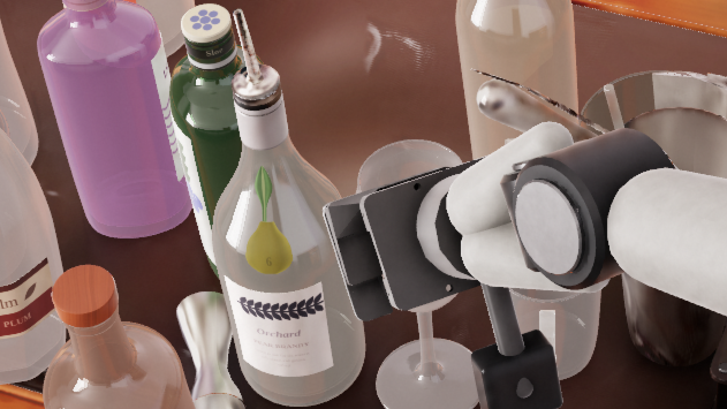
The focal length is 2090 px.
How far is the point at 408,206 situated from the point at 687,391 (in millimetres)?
321

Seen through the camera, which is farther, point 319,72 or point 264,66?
point 319,72

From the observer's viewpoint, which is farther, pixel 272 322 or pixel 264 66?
pixel 272 322

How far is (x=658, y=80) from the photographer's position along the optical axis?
139.6 centimetres

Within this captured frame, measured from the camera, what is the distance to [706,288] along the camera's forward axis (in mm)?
883

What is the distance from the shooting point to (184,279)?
1.450 meters

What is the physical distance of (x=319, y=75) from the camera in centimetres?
157.0

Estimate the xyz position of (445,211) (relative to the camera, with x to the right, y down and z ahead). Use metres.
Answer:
(0.042, 0.004, 1.075)

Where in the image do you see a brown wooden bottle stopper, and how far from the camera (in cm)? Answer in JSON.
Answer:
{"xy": [85, 298], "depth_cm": 113.0}

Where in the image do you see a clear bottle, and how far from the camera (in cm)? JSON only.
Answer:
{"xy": [309, 340], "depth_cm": 131.2}

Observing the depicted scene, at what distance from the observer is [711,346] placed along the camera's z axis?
1.353 metres

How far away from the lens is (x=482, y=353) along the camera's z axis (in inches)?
44.02

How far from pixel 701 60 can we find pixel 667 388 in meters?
0.294

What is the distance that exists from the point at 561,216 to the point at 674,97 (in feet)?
1.586

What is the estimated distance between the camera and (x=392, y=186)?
1123 mm

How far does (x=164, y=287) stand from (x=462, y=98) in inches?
10.53

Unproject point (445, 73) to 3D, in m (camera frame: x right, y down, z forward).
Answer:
(0.061, -0.098, 1.559)

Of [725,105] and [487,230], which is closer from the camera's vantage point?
[487,230]

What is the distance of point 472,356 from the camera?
44.08 inches

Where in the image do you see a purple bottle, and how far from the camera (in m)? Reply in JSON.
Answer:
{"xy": [107, 158], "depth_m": 1.415}
